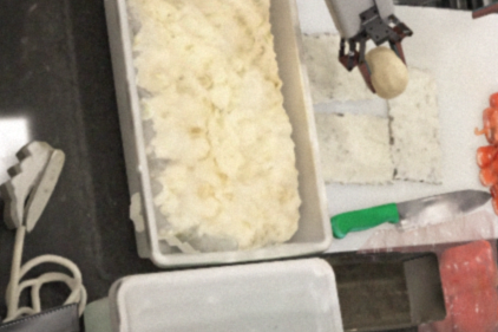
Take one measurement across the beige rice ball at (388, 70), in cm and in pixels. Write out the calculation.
Physical span ≈ 5.3 cm
Edge pixels: (370, 76), (405, 66)
Apparent span = √((405 - 370)² + (76 - 66)²) = 36 px
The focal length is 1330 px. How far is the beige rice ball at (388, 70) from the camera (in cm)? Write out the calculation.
Distance from the camera = focal length × physical span / apparent span = 1330 × 5.3 / 36 = 195.8 cm
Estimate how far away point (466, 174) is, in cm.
219.6
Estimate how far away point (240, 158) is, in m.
1.840
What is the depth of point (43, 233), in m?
1.657
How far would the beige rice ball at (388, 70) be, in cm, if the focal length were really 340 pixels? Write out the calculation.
Distance from the camera = focal length × physical span / apparent span = 340 × 5.3 / 36 = 50.1 cm
